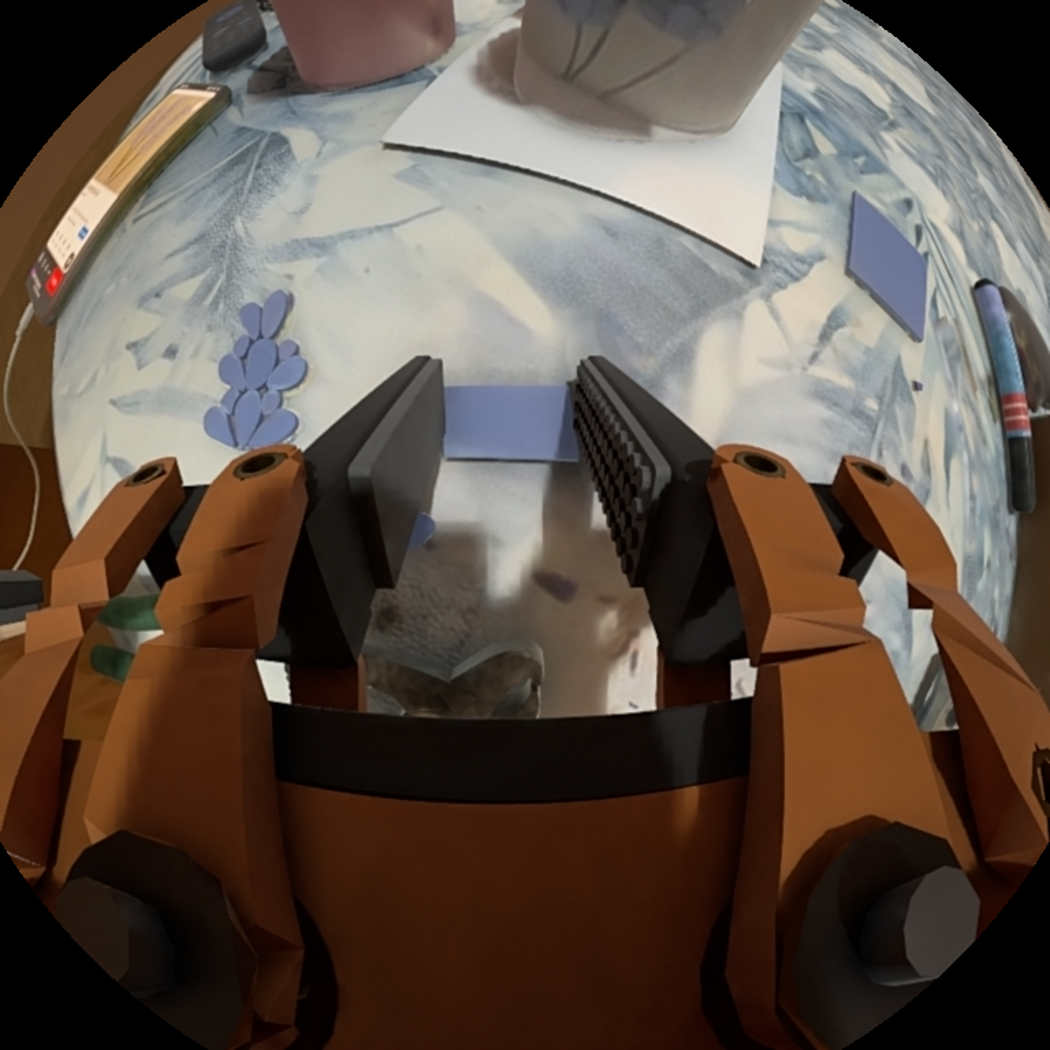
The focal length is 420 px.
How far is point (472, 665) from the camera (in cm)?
10.3
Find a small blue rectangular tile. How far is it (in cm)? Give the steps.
Pixel: (480, 417)
Endpoints: (445, 423), (572, 423)
Size in the image = 572 - 445 = 127 px
True size ~ 3.4 cm
Depth = focal length * true size / size in the image = 420 * 3.4 / 127 = 11.2 cm
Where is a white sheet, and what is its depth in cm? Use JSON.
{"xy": [734, 186], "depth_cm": 11.1}
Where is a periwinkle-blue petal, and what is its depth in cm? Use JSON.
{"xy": [244, 414], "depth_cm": 10.9}
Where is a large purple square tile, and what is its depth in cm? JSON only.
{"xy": [892, 283], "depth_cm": 11.5}
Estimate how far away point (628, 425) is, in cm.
6.1
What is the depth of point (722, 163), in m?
0.111
